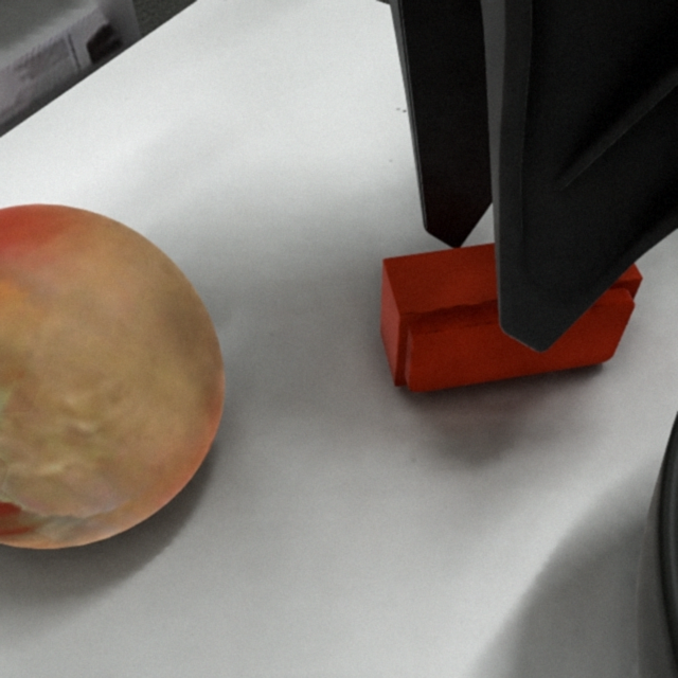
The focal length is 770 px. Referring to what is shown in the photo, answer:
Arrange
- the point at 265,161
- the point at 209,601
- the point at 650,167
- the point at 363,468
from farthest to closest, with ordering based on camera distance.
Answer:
1. the point at 265,161
2. the point at 363,468
3. the point at 209,601
4. the point at 650,167

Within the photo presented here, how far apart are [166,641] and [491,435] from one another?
3.72 inches

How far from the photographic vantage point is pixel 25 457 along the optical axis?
0.464ft

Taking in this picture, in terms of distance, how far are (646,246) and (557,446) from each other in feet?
0.23

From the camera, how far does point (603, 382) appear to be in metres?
0.21

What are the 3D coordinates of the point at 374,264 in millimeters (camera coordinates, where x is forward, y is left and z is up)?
(242, -11, 24)

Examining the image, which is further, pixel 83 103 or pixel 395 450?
pixel 83 103

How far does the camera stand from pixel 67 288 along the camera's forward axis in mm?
142

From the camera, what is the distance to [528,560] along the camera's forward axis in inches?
7.15

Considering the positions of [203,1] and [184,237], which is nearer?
[184,237]

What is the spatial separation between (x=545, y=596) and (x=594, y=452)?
0.138 ft

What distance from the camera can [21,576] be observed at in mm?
182

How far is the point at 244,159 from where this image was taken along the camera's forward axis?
275 millimetres

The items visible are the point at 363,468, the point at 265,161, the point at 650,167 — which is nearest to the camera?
the point at 650,167

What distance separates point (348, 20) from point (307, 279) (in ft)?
0.49

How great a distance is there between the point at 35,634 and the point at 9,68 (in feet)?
1.83

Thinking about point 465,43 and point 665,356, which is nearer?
point 465,43

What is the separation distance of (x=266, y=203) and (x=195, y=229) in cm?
2.6

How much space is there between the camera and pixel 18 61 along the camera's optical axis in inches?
24.30

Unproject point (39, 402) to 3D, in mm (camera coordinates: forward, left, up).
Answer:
(139, 54, -11)

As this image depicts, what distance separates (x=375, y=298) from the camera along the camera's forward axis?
0.23m

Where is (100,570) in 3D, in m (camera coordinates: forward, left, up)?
(0.182, 0.057, -0.055)

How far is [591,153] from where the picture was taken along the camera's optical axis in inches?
5.41
